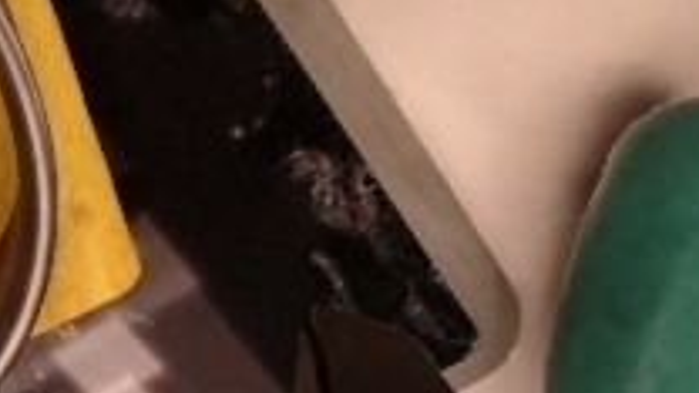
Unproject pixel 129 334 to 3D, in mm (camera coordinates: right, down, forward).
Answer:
(-35, 22, 170)

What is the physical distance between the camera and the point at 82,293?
0.477 feet

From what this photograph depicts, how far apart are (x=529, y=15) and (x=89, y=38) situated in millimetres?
62

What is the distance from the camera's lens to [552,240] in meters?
0.180

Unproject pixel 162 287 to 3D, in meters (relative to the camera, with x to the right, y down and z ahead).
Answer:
(-0.029, 0.014, 0.167)

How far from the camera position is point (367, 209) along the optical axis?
166mm

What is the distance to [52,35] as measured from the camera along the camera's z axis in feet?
0.444

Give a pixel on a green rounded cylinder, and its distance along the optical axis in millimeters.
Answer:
(697, 216), 153 millimeters

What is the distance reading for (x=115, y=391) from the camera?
175 mm

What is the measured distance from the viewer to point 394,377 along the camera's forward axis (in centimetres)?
9.9

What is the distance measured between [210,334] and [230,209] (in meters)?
0.023

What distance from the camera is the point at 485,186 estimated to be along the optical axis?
17.3 centimetres

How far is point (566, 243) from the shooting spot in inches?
7.11
